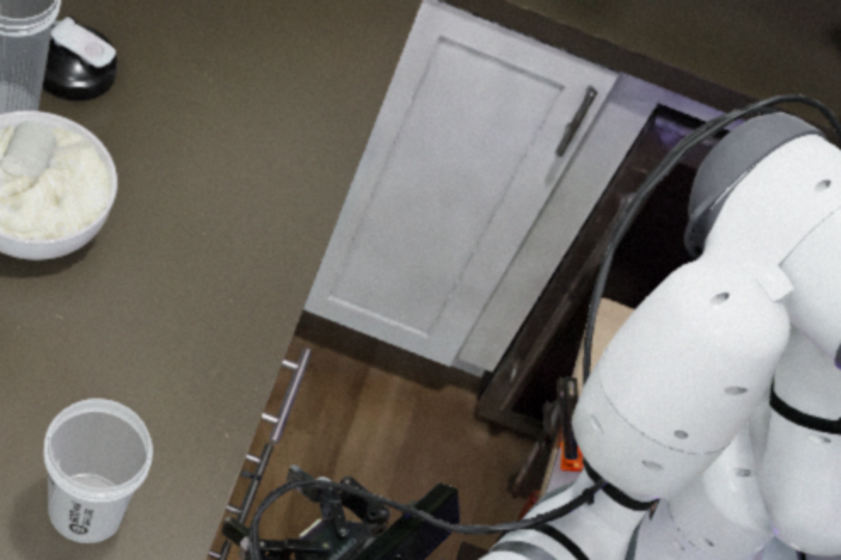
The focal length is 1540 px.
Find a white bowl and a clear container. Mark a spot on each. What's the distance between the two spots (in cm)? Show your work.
White bowl: at (34, 251), depth: about 151.5 cm
Clear container: at (87, 443), depth: about 141.7 cm
Difference in the image plane: about 19.6 cm
Depth difference = 151.5 - 141.7 = 9.8 cm
Total distance = sqrt(difference in the image plane^2 + depth difference^2) = sqrt(19.6^2 + 9.8^2) = 21.9 cm
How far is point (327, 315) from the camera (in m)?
2.58
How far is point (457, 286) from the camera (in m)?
2.42
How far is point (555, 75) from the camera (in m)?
2.01
